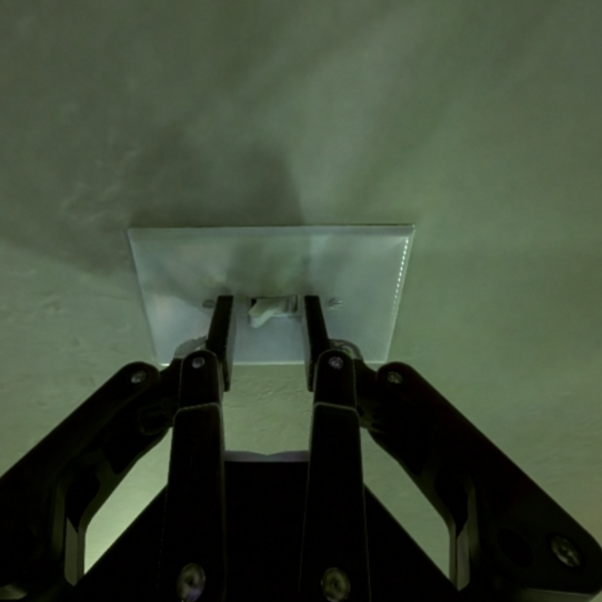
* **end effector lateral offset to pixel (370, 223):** right 4 cm
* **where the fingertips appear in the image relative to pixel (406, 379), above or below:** above
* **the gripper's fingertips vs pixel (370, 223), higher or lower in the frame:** lower
